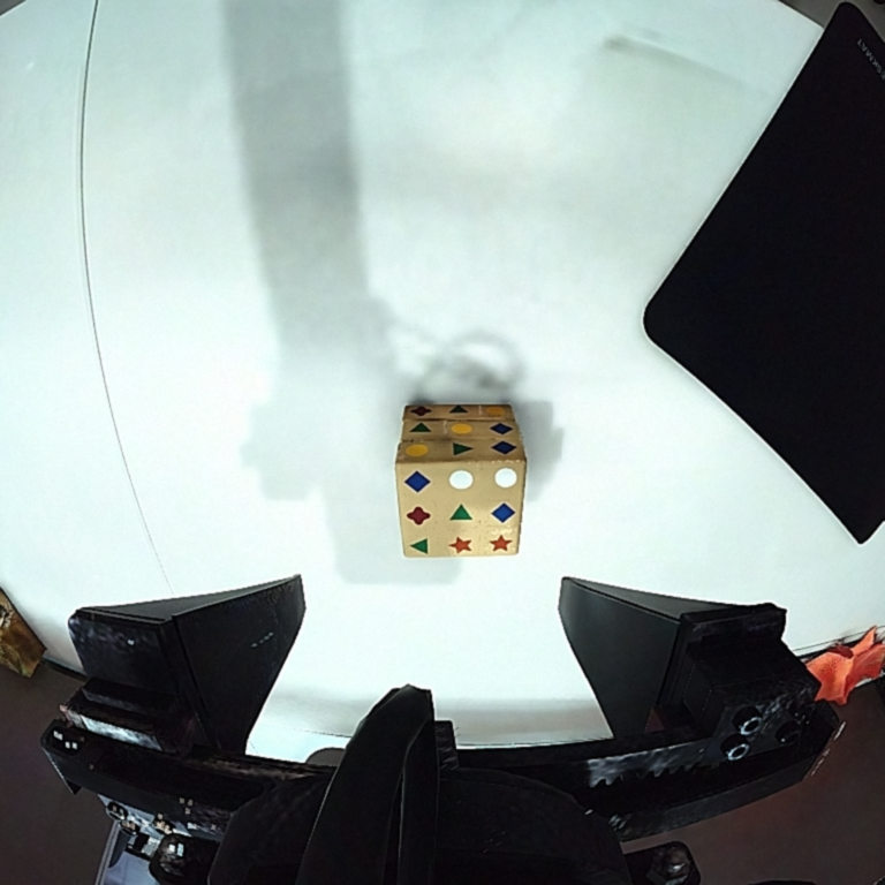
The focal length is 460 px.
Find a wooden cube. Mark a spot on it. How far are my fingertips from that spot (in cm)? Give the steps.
Where the fingertips would meet: at (433, 587), depth ≈ 15.1 cm
Wooden cube: at (448, 512), depth ≈ 20.7 cm
Forward = object depth - fingertip depth = 20.7 - 15.1 = 5.6 cm
Right of the fingertips ≈ 0.6 cm
Down from the fingertips ≈ -1.8 cm
Total distance = √(forward² + right² + down²) = √(5.6² + 0.6² + (-1.8)²) = 5.9 cm
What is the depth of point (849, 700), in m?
0.448
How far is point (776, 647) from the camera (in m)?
0.070
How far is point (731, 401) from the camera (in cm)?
23.6
